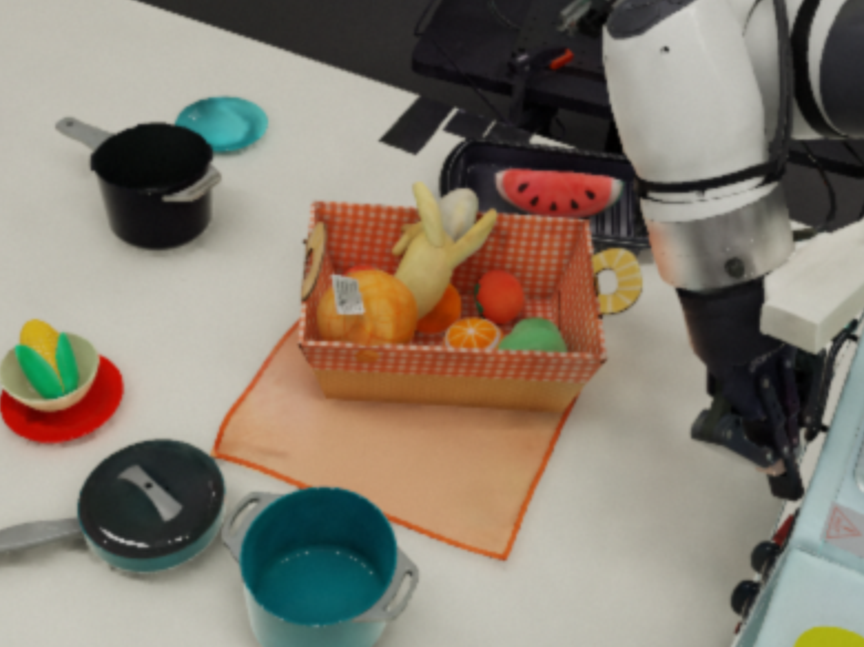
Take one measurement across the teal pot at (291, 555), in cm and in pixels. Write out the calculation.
Real span ~ 11.6 cm
Opposite edges: (246, 596), (398, 545)
Span in the image = sqrt((398 - 246)**2 + (596 - 545)**2) = 160 px
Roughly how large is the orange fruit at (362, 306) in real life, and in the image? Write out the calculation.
Real span ~ 8.4 cm
Opposite edges: (317, 306), (415, 306)
Span in the image = 415 - 317 = 98 px
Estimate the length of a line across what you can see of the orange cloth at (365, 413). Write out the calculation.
Real span ~ 27.7 cm
Opposite edges: (257, 373), (540, 478)
Span in the image = sqrt((540 - 257)**2 + (478 - 373)**2) = 302 px
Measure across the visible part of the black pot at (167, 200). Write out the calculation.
Real span ~ 13.1 cm
Opposite edges: (133, 247), (139, 124)
Span in the image = sqrt((139 - 133)**2 + (247 - 124)**2) = 123 px
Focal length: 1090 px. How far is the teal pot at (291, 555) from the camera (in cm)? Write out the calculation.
Depth = focal length * real span / span in the image = 1090 * 11.6 / 160 = 79.0 cm
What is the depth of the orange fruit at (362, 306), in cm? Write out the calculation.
Depth = focal length * real span / span in the image = 1090 * 8.4 / 98 = 93.4 cm
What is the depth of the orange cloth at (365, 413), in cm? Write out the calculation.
Depth = focal length * real span / span in the image = 1090 * 27.7 / 302 = 100.0 cm
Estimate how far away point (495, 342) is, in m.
1.00
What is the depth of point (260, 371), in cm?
100.7
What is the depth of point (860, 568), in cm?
68.5
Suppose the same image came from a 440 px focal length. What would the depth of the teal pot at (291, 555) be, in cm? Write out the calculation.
Depth = focal length * real span / span in the image = 440 * 11.6 / 160 = 31.9 cm
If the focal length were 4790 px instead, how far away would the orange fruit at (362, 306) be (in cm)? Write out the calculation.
Depth = focal length * real span / span in the image = 4790 * 8.4 / 98 = 410.6 cm
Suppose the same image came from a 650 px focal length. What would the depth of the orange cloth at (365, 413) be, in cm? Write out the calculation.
Depth = focal length * real span / span in the image = 650 * 27.7 / 302 = 59.6 cm
